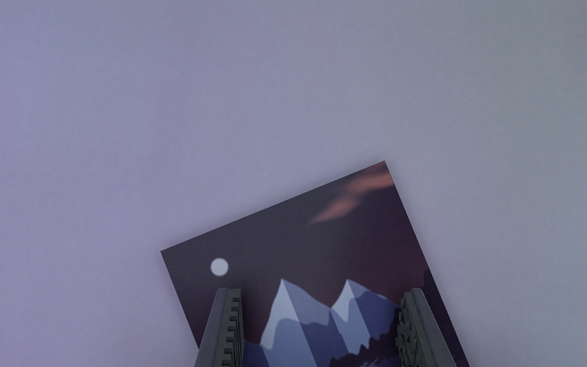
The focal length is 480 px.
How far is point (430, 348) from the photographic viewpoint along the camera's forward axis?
12.8 centimetres

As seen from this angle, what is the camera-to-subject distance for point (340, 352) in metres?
0.18

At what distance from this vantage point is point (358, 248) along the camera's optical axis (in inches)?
7.00

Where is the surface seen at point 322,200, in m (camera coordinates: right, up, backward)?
(0.011, -0.007, -0.178)

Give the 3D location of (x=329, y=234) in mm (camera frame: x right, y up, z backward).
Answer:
(13, -19, -178)

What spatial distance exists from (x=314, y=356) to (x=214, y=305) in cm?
5.4

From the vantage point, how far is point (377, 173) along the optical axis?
17.9 centimetres

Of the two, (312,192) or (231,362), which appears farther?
(312,192)

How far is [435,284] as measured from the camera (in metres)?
0.18

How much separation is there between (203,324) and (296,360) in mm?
37

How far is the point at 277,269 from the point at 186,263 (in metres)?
0.03

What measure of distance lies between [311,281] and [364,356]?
0.03 meters

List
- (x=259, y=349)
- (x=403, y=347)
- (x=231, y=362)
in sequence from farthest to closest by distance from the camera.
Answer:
(x=259, y=349) > (x=403, y=347) > (x=231, y=362)

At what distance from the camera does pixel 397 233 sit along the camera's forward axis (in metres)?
0.18

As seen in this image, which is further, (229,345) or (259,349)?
(259,349)

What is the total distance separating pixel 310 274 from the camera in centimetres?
17.7

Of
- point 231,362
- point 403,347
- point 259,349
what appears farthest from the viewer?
point 259,349

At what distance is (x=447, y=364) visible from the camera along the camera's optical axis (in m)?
0.12

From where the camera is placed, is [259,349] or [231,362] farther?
[259,349]

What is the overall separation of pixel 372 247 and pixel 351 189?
0.075 feet

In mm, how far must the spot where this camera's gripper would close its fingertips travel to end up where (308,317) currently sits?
23

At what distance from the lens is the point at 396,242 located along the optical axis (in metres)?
0.18

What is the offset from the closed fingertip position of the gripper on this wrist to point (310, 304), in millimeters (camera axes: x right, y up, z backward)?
(-2, -1, -23)

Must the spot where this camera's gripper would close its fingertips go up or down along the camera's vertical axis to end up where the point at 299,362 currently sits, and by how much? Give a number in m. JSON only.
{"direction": "down", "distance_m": 0.023}

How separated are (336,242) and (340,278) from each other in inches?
0.52

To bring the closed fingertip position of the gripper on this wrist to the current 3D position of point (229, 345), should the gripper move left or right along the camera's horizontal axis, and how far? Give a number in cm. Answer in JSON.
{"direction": "left", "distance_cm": 2.5}

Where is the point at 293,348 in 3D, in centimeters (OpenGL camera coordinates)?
(0.0, -6.1, -17.6)
